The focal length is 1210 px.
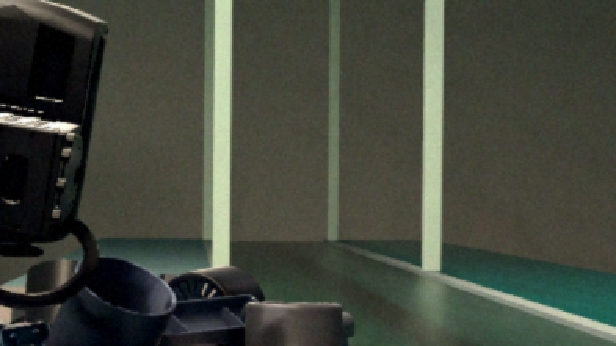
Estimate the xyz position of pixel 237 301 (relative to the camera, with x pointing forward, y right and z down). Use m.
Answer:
(0.802, -0.047, 0.085)

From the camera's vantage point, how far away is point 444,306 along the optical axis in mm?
1857

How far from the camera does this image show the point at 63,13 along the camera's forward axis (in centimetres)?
55.9

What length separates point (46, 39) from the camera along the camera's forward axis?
56.4 cm

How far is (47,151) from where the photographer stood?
465 mm

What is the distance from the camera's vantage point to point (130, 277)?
0.717 metres

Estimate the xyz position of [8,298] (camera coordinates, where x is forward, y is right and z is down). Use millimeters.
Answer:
(471, -117, 49)

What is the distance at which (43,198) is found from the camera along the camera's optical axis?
465mm

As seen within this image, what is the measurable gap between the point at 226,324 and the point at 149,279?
3.70 inches

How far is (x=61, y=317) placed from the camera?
0.679 metres

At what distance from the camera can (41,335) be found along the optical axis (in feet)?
2.560

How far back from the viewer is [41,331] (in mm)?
779

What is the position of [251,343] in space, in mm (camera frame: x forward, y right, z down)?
(738, -35, 105)
